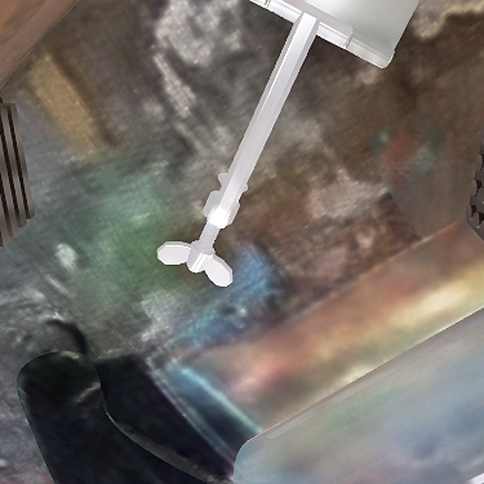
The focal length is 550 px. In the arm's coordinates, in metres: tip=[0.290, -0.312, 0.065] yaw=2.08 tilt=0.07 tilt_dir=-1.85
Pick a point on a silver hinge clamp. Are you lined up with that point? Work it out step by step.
Silver hinge clamp: pixel (389, 21)
Spot straight below the gripper: (262, 105)
Error right in the picture ≈ 0.037 m
Error up in the picture ≈ 0.026 m
Picture right, in the arm's axes = (cos(yaw), sin(yaw)) = (cos(2.08), sin(2.08)) = (-0.487, 0.873)
Picture up, in the arm's axes = (-sin(yaw), cos(yaw)) = (-0.873, -0.487)
Move = error right · picture right + error up · picture up = 0.037 · (-0.487, 0.873) + 0.026 · (-0.873, -0.487) = (-0.041, 0.020) m
New position = tip + move = (0.290, -0.312) + (-0.041, 0.020) = (0.249, -0.292) m
Length of the move = √((-0.041)² + 0.020²) = 0.046 m
Lined up (within 0.02 m)? 0.046 ≥ 0.02, so no
